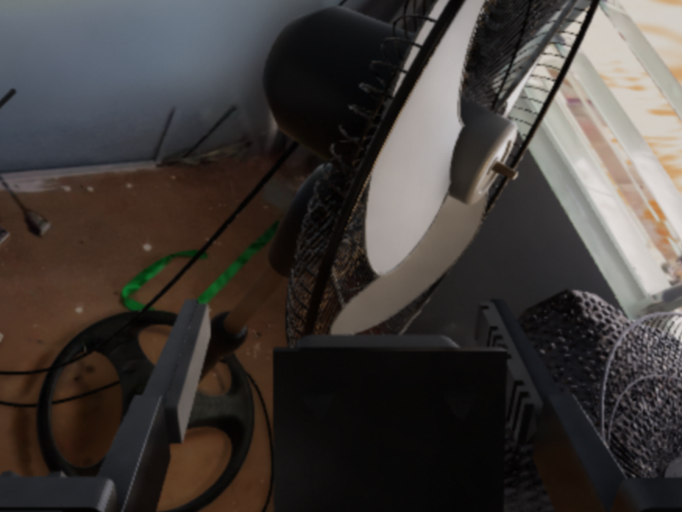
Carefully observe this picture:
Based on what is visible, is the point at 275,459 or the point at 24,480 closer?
the point at 275,459

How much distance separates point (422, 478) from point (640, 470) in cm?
70.6

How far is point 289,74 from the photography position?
0.45 metres

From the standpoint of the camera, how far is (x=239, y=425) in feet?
4.05

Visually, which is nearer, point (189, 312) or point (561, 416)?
point (561, 416)

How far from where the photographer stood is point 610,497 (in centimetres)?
10.8

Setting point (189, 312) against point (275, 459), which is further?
point (189, 312)

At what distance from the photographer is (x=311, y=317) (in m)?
0.32

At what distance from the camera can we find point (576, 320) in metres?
0.80

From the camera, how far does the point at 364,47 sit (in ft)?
1.43

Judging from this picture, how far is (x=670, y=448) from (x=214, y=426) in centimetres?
84.0

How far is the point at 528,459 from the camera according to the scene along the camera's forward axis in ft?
2.37

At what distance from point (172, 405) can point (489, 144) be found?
0.34 meters

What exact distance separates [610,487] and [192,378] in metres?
0.09

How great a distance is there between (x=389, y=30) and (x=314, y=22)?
56mm

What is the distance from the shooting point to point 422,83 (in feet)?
1.05

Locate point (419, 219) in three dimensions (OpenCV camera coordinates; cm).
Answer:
(5.1, -2.4, 39.8)

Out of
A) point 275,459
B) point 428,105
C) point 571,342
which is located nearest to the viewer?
point 275,459

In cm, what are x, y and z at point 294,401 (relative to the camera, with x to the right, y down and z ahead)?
(-0.5, 1.7, 6.9)

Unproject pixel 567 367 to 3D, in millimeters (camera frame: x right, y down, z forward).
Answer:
(284, 141, 771)

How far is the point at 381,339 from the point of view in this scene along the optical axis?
8.4cm

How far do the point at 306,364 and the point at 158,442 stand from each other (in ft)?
0.23

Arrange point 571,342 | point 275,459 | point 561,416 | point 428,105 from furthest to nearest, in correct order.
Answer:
1. point 571,342
2. point 428,105
3. point 561,416
4. point 275,459
